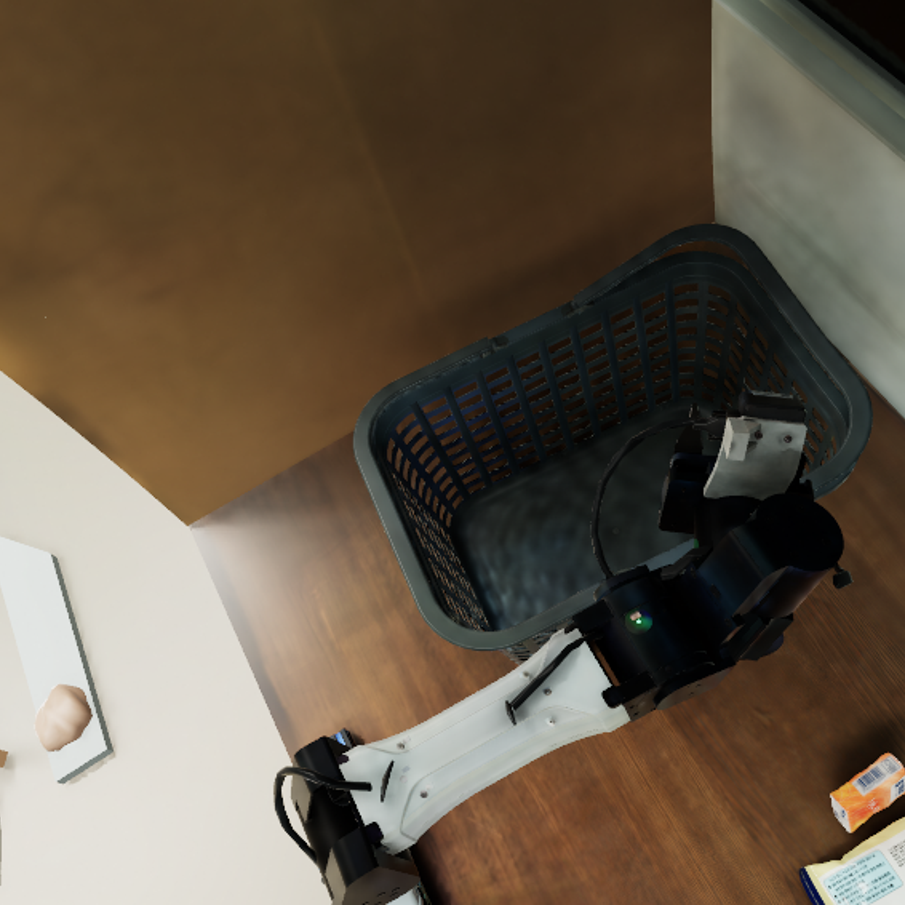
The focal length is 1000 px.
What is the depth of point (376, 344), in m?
1.228
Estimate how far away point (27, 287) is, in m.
0.924
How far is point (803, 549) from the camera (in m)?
0.599
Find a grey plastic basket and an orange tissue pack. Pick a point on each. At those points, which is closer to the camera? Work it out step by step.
Grey plastic basket: pixel (530, 566), depth ≈ 115.8 cm
Orange tissue pack: pixel (872, 785), depth ≈ 95.3 cm
Depths: 95.3 < 115.8
Answer: orange tissue pack
